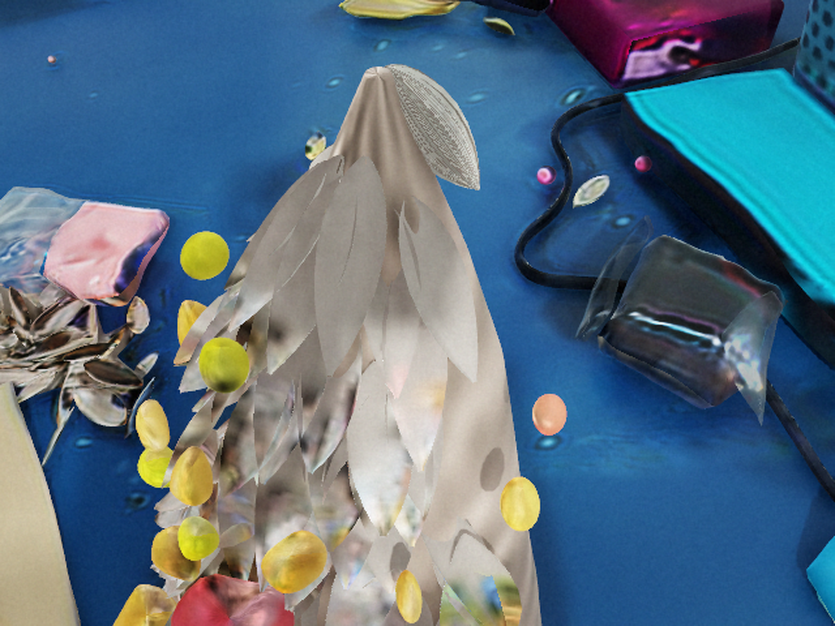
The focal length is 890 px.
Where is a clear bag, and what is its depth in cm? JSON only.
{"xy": [103, 249], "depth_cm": 32.9}
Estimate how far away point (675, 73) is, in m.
0.431
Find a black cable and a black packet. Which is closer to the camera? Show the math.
Black cable: pixel (543, 279), depth ≈ 34.1 cm
Black packet: pixel (694, 312), depth ≈ 30.3 cm
Comparison: 30.3 < 34.1
Answer: black packet
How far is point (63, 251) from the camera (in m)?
0.331
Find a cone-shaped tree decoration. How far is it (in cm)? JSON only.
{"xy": [392, 313], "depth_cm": 10.6}
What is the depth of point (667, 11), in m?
0.418
